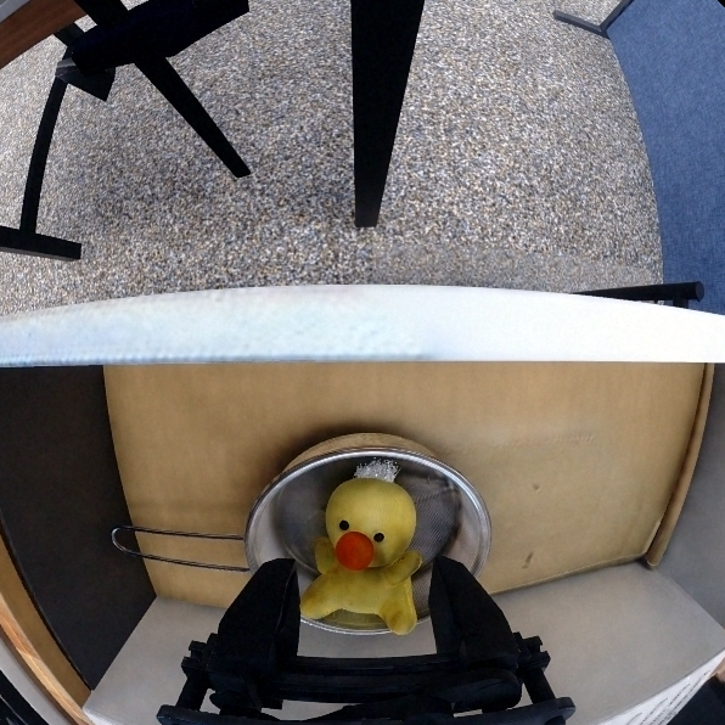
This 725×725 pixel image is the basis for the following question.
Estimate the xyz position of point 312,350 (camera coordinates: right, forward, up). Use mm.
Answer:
(-9, 61, 2)

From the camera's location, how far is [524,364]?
0.460ft

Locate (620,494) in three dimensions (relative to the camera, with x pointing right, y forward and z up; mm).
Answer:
(149, 158, -74)

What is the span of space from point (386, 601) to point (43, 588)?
13.9 centimetres

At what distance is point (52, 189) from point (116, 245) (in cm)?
28.5

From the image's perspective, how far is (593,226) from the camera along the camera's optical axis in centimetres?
55.8

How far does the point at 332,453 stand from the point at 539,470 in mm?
103

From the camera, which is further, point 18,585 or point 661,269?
point 661,269

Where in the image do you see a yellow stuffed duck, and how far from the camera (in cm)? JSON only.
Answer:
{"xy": [366, 510], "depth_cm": 12.0}

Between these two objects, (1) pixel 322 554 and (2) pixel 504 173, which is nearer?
(1) pixel 322 554

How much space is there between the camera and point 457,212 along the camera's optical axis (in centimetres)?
55.5

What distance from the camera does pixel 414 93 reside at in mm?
526

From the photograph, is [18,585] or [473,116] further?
[473,116]

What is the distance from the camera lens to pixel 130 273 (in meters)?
0.556

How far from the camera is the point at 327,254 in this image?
561 millimetres

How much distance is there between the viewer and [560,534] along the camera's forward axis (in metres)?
0.160

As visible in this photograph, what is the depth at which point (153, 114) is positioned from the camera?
51.7 cm

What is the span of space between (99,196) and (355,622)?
0.810m
